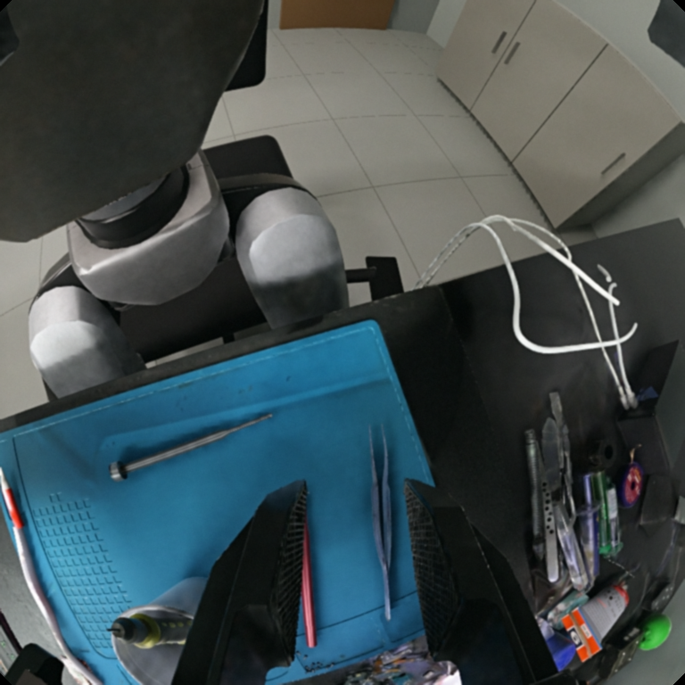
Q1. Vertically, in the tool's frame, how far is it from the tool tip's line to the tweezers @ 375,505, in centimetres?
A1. 7.1 cm down

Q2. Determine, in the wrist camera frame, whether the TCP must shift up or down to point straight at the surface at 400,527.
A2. down

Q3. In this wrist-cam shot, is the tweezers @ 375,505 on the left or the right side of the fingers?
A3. right

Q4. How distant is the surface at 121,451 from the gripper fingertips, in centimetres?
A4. 16.3 cm

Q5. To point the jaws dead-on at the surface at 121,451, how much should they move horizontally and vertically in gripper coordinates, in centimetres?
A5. 14.3 cm left, then 4.1 cm down

